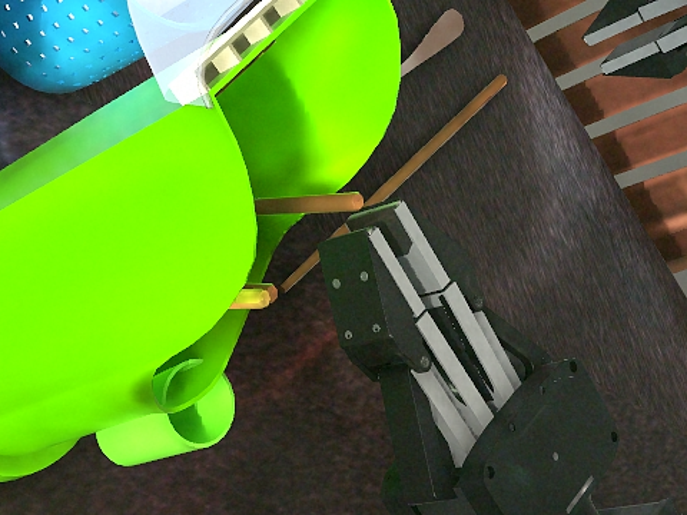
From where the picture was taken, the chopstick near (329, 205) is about 753 mm away.
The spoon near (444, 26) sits 1157 mm from the camera.
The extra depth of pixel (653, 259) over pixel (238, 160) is 582 mm.
